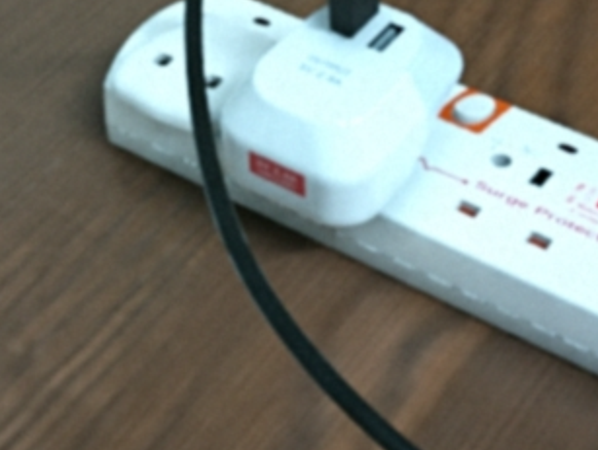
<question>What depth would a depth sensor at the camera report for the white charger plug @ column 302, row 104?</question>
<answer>about 446 mm</answer>
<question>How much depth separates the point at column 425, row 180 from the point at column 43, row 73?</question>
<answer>about 76 mm</answer>
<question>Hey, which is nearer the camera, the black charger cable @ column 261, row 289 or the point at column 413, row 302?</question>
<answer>the black charger cable @ column 261, row 289</answer>
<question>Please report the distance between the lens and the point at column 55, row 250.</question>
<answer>about 491 mm</answer>
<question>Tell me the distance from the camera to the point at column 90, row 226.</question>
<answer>about 498 mm</answer>
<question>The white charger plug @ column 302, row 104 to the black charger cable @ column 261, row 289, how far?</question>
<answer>about 141 mm</answer>
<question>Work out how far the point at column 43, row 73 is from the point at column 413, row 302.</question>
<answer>about 157 mm</answer>
